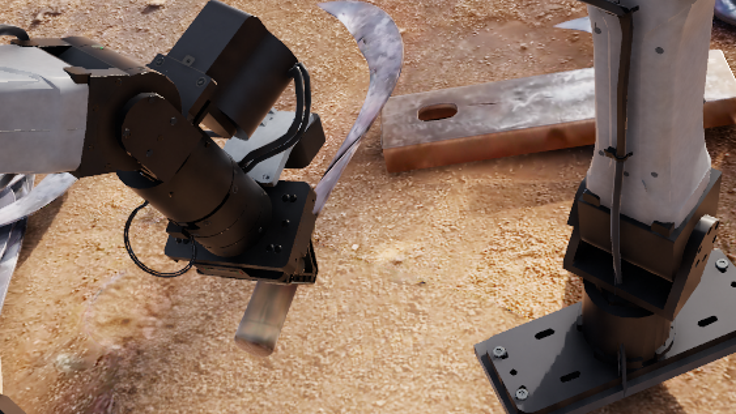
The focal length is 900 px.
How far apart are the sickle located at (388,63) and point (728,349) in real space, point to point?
About 35.7 centimetres
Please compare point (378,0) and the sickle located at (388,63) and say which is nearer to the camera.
The sickle located at (388,63)
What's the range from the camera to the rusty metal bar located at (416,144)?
About 87.7 centimetres
